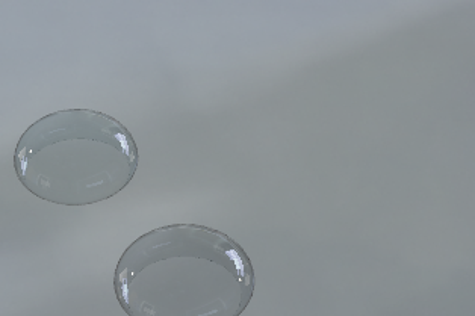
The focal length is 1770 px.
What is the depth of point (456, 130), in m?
0.261
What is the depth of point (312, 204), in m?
0.249
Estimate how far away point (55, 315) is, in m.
0.233
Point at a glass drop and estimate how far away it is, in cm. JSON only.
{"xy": [156, 281], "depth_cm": 22.7}
